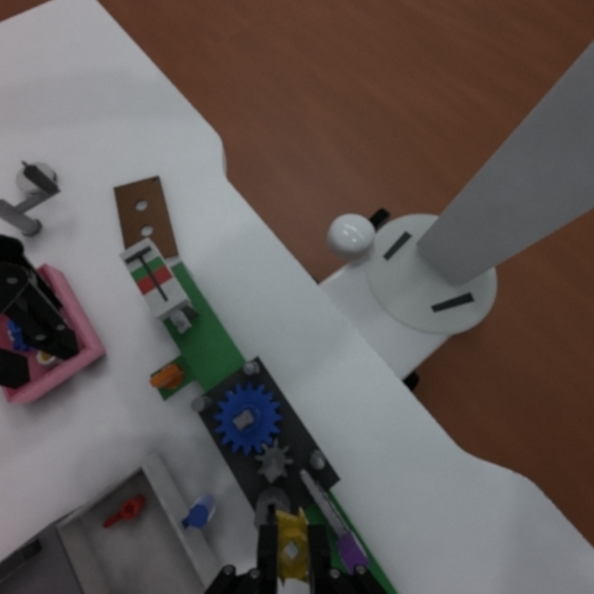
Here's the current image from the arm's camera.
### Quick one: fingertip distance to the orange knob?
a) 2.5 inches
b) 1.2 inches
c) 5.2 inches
c

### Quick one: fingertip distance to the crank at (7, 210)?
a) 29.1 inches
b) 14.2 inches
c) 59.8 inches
b

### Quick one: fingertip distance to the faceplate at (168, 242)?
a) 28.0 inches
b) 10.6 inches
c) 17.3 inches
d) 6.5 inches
b

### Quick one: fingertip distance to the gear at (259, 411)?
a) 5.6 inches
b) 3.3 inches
b

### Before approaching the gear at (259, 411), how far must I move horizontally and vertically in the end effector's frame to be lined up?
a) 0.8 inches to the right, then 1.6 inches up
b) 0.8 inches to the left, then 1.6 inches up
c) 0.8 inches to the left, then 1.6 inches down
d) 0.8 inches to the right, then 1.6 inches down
b

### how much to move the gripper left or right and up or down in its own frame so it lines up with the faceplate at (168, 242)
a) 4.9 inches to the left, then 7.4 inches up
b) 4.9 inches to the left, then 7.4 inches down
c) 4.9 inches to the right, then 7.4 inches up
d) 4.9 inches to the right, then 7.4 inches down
a

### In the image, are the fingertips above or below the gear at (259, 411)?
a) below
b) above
a

